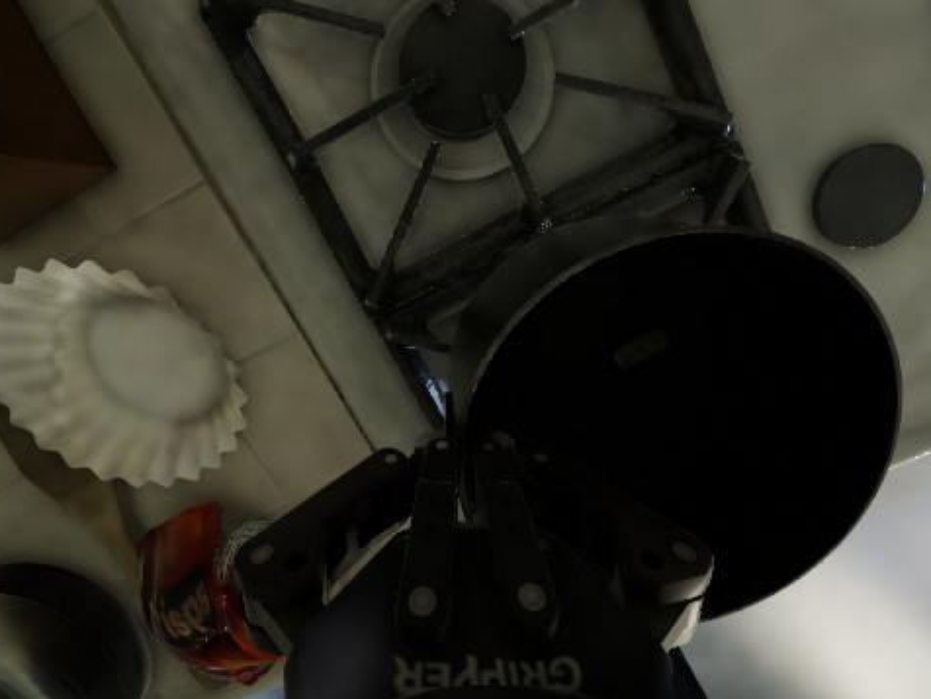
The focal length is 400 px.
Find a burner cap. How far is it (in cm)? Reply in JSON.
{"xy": [877, 208], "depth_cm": 25.5}
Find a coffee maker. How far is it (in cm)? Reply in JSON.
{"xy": [108, 662], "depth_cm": 29.4}
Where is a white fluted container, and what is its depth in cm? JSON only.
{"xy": [171, 384], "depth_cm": 27.8}
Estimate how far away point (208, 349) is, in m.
0.272
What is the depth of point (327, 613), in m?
0.093
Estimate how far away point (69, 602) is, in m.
0.296
